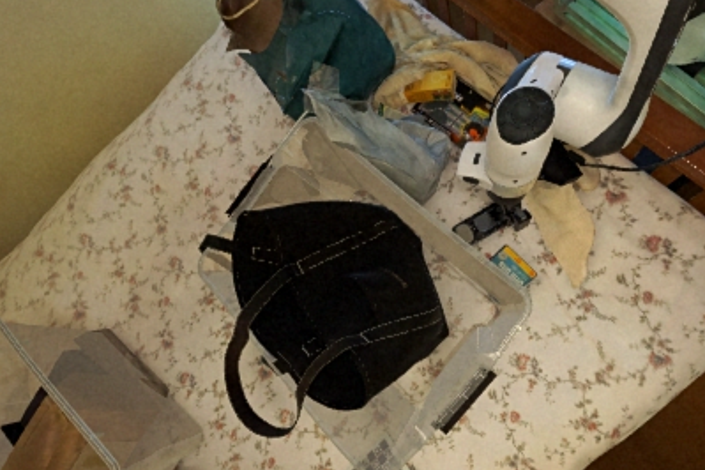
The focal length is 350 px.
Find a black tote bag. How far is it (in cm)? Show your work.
Position in the image: (317, 324)
Endpoints: (288, 205), (353, 409)
Size in pixels = sqrt((353 - 288)^2 + (409 - 205)^2) = 214 px
True size ≈ 37.7 cm
Depth = focal length * true size / size in pixels = 350 * 37.7 / 214 = 61.7 cm
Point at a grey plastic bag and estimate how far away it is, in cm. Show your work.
Position in the image: (412, 151)
Endpoints: (309, 80), (441, 175)
Size in pixels = sqrt((441 - 309)^2 + (175 - 80)^2) = 163 px
True size ≈ 30.9 cm
Depth = focal length * true size / size in pixels = 350 * 30.9 / 163 = 66.3 cm
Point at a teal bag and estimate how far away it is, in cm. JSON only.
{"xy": [363, 46], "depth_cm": 74.3}
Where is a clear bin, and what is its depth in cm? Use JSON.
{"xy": [128, 442], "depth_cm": 73.3}
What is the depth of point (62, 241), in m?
1.07
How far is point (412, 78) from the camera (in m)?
0.82
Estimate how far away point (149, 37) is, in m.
1.22
